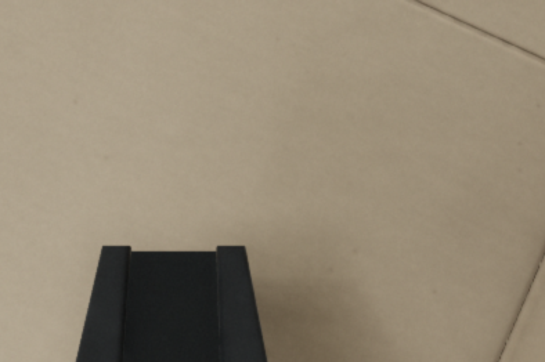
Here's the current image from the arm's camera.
In the pointing direction, the distance still to close between the jaws and the spot at column 350, row 33 is 85 mm.
With respect to the fingers, the spot at column 350, row 33 is located on the right.
